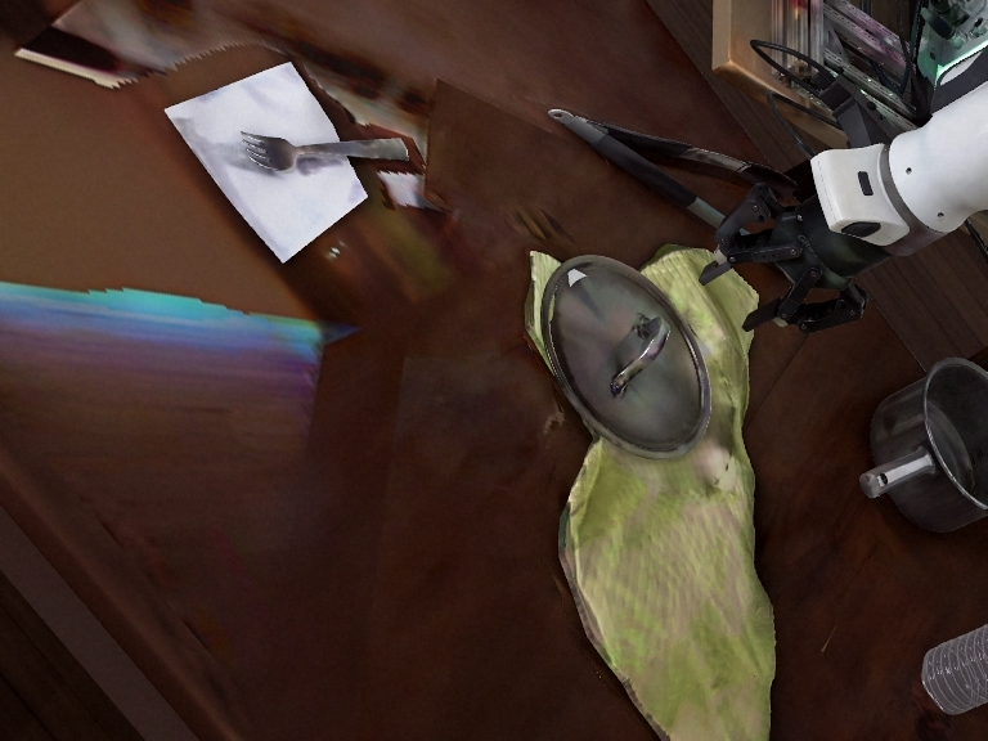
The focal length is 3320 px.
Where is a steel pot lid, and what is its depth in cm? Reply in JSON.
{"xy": [632, 342], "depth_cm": 286.2}
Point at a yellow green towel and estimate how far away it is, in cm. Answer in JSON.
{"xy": [655, 574], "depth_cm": 275.5}
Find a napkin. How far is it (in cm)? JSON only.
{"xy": [302, 205], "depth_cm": 266.1}
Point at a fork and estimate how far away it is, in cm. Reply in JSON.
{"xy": [278, 157], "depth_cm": 266.0}
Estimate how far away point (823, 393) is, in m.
3.061
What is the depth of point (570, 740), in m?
2.638
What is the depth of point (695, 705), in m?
2.746
